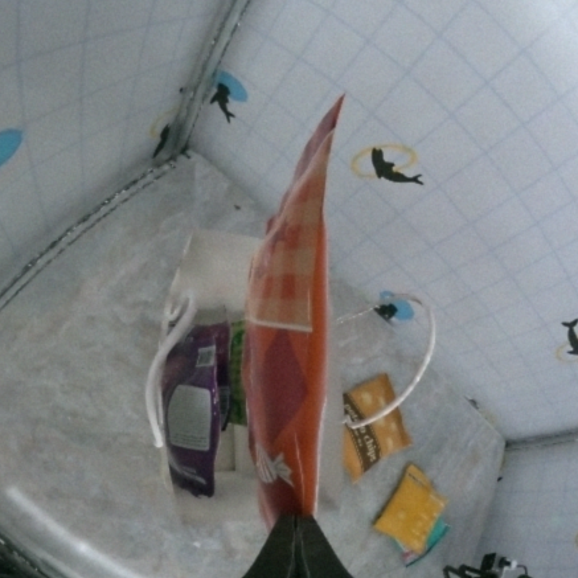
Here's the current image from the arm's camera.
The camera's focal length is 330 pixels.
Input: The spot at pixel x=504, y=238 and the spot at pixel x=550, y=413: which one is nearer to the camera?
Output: The spot at pixel x=504, y=238, it seems.
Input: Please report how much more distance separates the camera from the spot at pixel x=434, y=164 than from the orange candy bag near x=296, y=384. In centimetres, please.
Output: It's 35.6 centimeters farther away.
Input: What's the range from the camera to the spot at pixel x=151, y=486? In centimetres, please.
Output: 35.7 centimeters from the camera.
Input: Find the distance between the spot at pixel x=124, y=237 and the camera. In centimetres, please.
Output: Roughly 47.4 centimeters.
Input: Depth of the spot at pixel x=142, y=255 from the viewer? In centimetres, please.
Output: Depth: 47.8 centimeters.
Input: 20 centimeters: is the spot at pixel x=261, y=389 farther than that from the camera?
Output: nope
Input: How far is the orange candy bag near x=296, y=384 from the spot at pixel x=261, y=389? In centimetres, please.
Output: Close to 1.4 centimeters.
